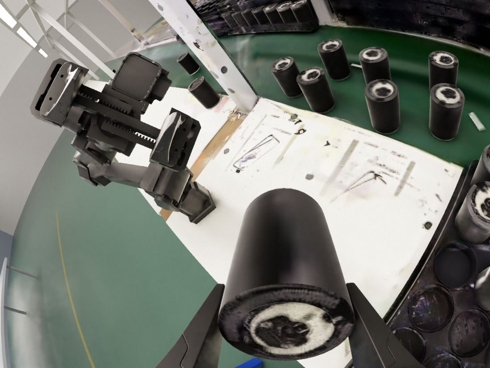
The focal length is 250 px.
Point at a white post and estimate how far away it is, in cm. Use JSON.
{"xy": [218, 62], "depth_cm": 49.1}
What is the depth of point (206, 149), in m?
0.642
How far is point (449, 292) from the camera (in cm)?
26.8
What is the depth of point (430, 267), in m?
0.292
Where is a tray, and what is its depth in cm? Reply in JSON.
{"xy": [341, 2], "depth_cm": 54.1}
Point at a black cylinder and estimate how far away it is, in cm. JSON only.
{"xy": [256, 316], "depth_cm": 10.1}
